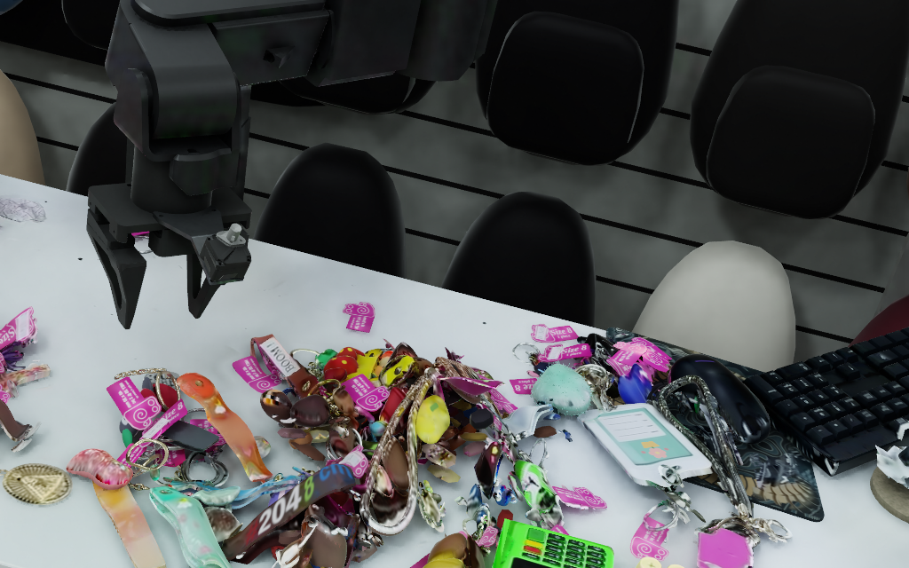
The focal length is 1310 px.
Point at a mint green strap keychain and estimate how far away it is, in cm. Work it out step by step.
Pixel: (196, 534)
Edges: (177, 536), (208, 518)
Apparent span = sqrt((208 - 177)**2 + (536 - 518)**2) = 36 px
True span ~ 2.6 cm
Depth = focal length * true span / apparent span = 1310 * 2.6 / 36 = 94.6 cm
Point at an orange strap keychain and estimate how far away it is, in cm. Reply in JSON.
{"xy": [217, 415], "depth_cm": 99.5}
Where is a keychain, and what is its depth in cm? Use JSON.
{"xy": [110, 487], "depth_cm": 95.1}
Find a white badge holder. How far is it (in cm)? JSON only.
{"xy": [651, 440], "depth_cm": 108.4}
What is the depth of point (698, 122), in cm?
209.4
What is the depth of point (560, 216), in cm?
225.8
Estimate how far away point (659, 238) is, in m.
2.442
